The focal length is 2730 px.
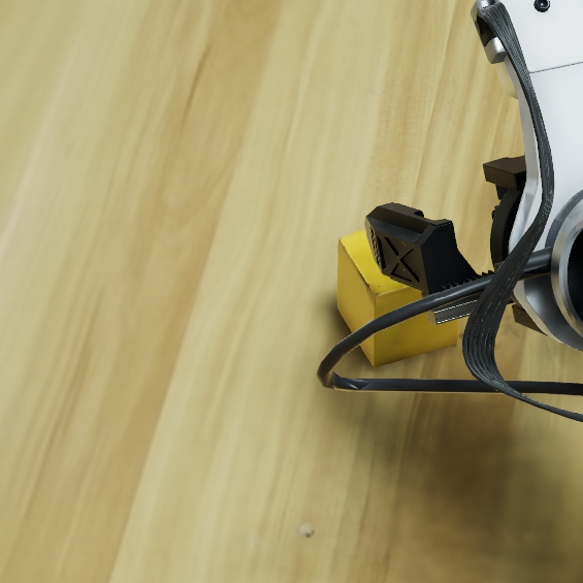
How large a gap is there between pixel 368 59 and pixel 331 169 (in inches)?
3.16

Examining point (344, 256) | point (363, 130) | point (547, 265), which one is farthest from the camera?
point (363, 130)

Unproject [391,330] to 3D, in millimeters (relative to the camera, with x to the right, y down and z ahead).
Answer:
(40, 15, 1079)

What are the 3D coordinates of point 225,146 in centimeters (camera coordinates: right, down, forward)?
(-2.9, -6.4, 119.4)

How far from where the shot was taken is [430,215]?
3.803 feet

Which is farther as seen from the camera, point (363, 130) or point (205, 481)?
point (363, 130)

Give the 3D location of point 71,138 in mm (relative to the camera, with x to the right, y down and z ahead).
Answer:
(-96, -67, 1199)

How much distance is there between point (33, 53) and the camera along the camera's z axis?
124.5 cm

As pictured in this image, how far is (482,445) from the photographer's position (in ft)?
3.471

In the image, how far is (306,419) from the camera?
1.069 metres

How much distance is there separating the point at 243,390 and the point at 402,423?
0.215 feet

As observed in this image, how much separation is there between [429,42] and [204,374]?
23.8 cm

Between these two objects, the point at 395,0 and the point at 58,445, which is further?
the point at 395,0

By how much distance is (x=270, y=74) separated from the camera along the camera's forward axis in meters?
1.232

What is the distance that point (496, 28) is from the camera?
891 millimetres

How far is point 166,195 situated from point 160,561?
21.0 centimetres

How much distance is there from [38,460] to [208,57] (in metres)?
0.262

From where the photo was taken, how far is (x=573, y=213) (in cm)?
90.9

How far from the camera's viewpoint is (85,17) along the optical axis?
126.5 centimetres

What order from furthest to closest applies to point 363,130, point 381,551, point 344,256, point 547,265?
1. point 363,130
2. point 344,256
3. point 381,551
4. point 547,265

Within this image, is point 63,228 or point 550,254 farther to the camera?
point 63,228

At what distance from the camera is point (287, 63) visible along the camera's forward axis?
123.8 centimetres

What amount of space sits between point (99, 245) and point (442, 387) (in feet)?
0.825
